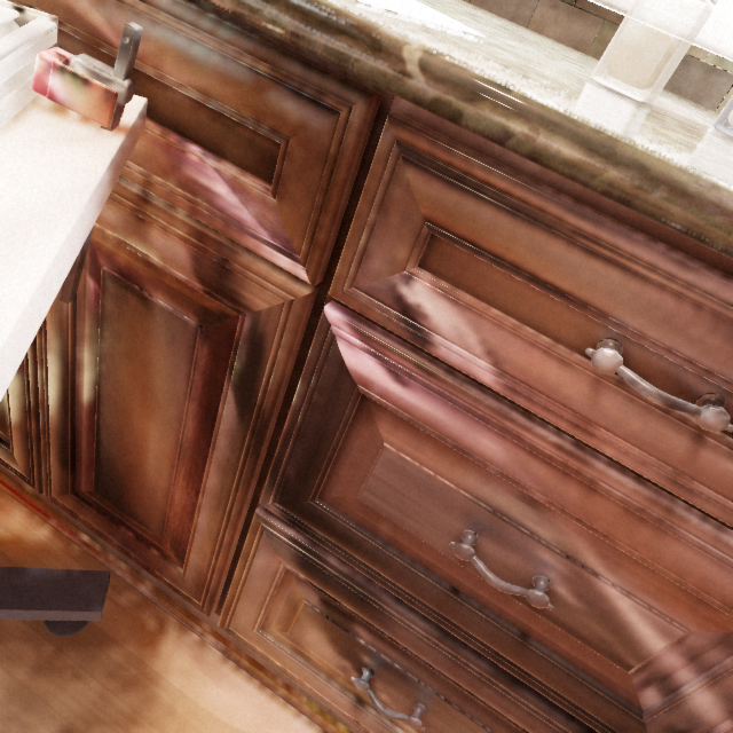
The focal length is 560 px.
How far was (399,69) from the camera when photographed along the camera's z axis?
0.349 m

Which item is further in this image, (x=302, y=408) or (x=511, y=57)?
(x=302, y=408)

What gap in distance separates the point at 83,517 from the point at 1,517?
0.220m

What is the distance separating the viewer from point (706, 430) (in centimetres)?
37.2

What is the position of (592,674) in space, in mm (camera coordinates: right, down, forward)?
(221, 301, 549)

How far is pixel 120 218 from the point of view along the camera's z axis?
1.769ft

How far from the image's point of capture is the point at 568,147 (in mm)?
328

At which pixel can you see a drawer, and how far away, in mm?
(633, 307), 371 mm

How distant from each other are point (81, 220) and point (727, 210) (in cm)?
34.9

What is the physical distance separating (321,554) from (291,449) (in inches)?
5.84

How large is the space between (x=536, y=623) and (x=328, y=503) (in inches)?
9.43

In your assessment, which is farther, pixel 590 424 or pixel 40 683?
pixel 40 683

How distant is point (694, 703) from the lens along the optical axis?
0.500m

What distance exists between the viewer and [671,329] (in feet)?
1.202

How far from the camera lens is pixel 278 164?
44.5cm

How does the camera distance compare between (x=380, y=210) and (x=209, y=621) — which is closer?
(x=380, y=210)

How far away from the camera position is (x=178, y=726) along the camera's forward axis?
81.7 centimetres

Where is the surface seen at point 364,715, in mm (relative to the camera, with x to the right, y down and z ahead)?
(-2, 472, 759)
